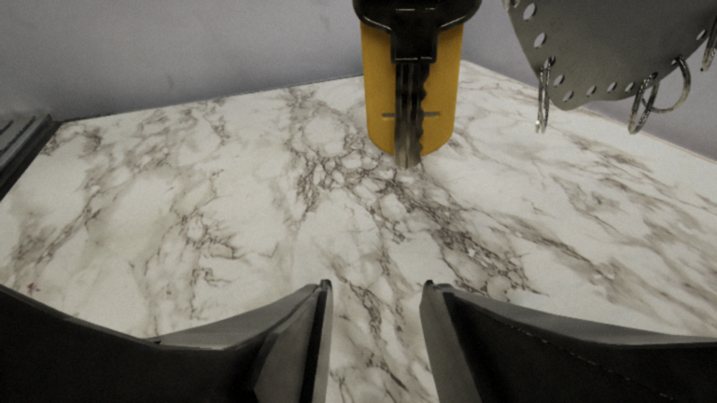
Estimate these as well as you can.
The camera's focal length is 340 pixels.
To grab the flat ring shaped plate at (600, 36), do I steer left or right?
right
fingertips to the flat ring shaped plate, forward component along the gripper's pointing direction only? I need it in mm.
33
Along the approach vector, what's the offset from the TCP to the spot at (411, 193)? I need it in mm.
205
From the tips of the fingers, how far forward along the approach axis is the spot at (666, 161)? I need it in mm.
246
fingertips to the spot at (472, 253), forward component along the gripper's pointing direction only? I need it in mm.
123
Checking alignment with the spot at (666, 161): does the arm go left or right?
right
